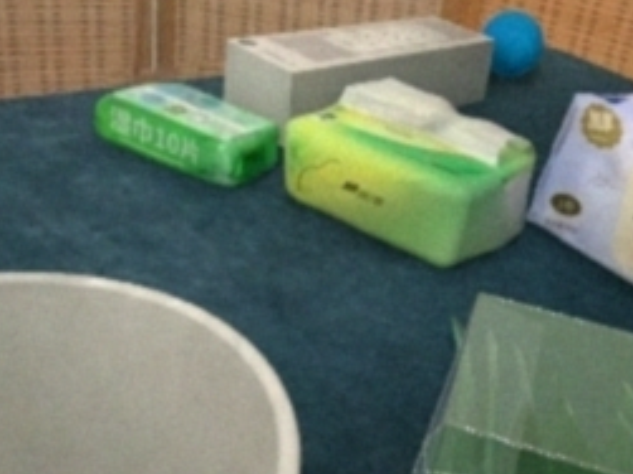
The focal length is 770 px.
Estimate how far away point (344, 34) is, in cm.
65.7
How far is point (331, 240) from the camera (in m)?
0.476
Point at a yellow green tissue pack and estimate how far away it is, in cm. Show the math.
Position in the image: (341, 157)
Opposite edges: (300, 115), (524, 223)
Span in pixels = √((524 − 300)² + (223 − 115)²) = 249 px
Physical span ≈ 16.0 cm
Depth = focal length × physical span / span in pixels = 770 × 16.0 / 249 = 49.5 cm
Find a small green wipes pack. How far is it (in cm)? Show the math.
Position in the image: (205, 139)
Opposite edges: (103, 96), (274, 164)
Span in pixels = √((274 − 103)² + (164 − 96)²) = 184 px
Physical span ≈ 12.6 cm
Depth = focal length × physical span / span in pixels = 770 × 12.6 / 184 = 52.7 cm
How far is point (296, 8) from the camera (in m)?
1.262
